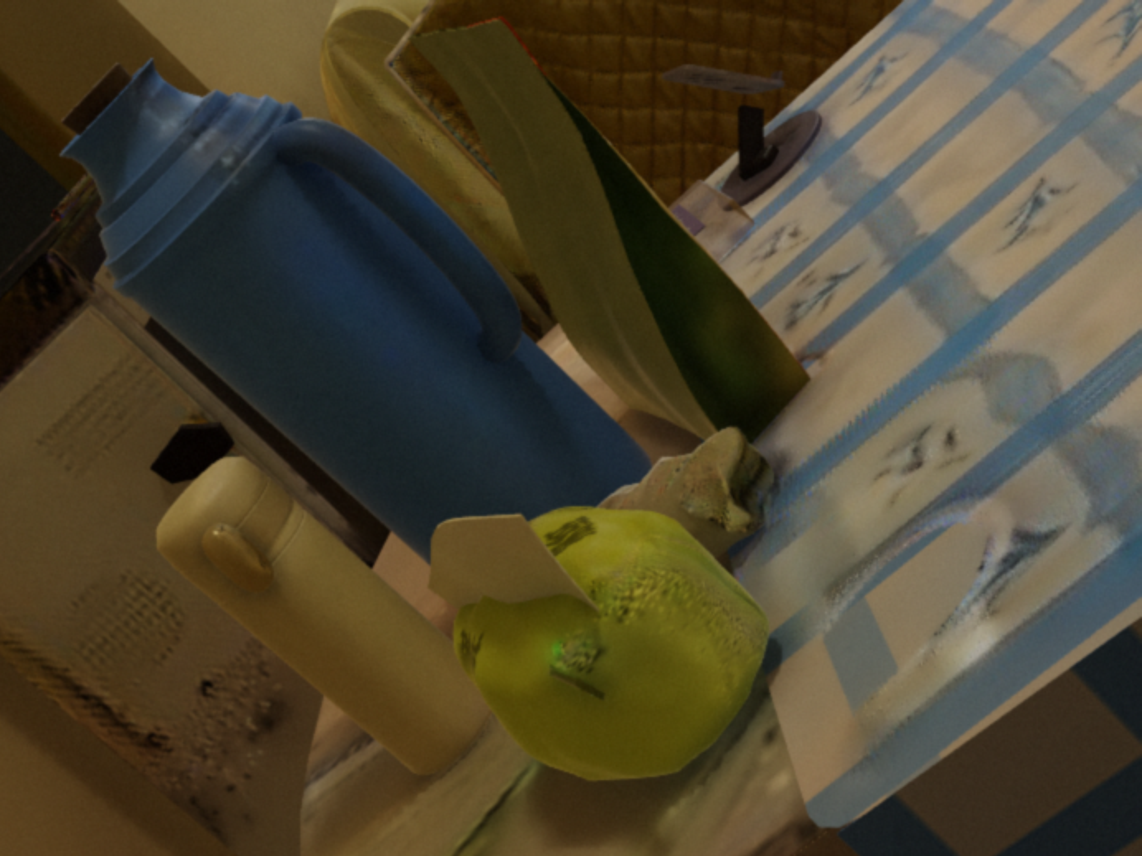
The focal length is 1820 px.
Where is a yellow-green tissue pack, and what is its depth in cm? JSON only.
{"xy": [639, 599], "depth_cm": 72.9}
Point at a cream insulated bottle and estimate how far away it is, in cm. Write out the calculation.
Position in the image: (283, 607)
Edge pixels: (186, 489), (469, 745)
Size in the image = sqrt((469 - 186)^2 + (745 - 489)^2) = 382 px
True size: about 19.4 cm
Distance = focal length * true size / size in the image = 1820 * 19.4 / 382 = 92.4 cm
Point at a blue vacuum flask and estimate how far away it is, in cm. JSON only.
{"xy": [368, 353], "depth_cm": 92.3}
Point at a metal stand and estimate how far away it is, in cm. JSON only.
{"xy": [783, 147], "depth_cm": 123.4}
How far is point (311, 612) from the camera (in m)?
0.90
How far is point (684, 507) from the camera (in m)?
0.85
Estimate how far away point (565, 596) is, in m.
0.74
